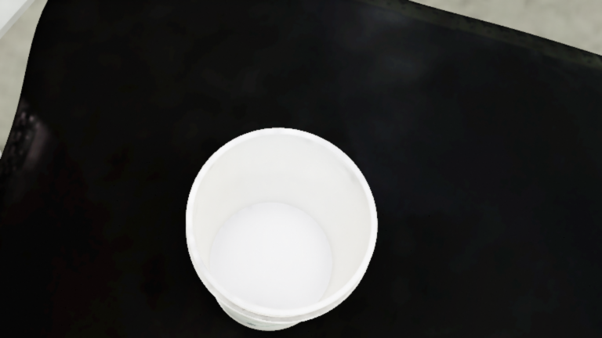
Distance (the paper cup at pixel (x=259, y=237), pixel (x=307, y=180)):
4.4 cm
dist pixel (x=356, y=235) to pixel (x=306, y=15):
14.0 cm
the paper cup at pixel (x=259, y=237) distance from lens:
85.0 cm
